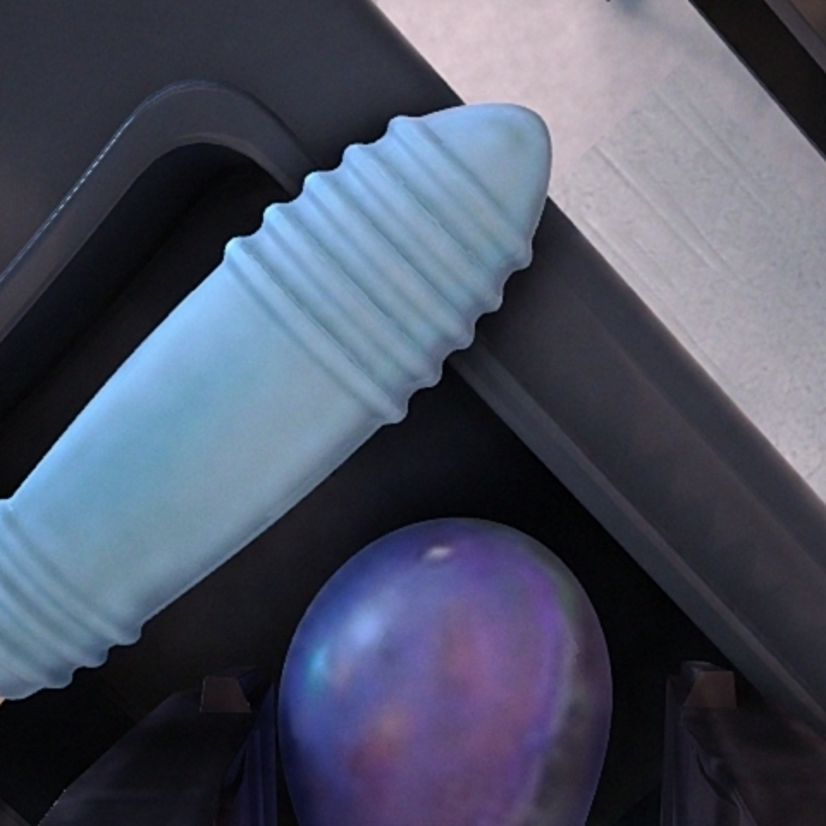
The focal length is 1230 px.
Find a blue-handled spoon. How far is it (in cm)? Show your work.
Position in the image: (422, 226)
Edge pixels: (98, 393), (248, 543)
Size in pixels = √((248 − 98)² + (543 − 393)²) = 212 px
True size ≈ 2.1 cm
Depth = focal length × true size ÷ size in pixels = 1230 × 2.1 ÷ 212 = 12.2 cm
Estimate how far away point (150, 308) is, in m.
0.165
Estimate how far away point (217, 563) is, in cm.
12.5
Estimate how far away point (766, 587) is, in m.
0.142
